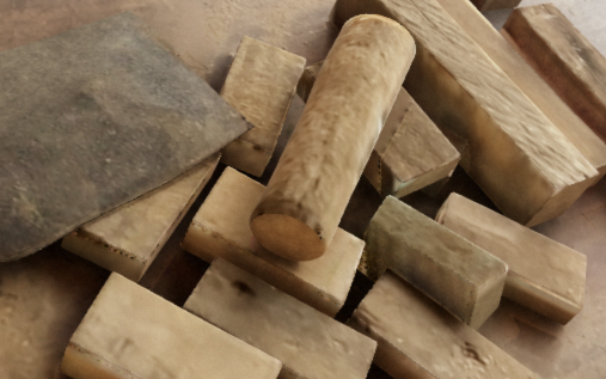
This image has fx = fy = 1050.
The block at column 181, row 359 and the long wooden cylinder at column 332, row 159 sit about 2.5 inches from each other.
The photo places the long wooden cylinder at column 332, row 159 at a depth of 10.5 inches.
Checking the spot at pixel column 150, row 66 against the block at column 181, row 359, the one with less depth is the block at column 181, row 359.
The estimated depth of the spot at pixel column 20, row 248 from the camera is 9.8 inches.
The actual distance between the spot at pixel column 124, row 368 and the spot at pixel column 41, row 212 is close to 1.9 inches.
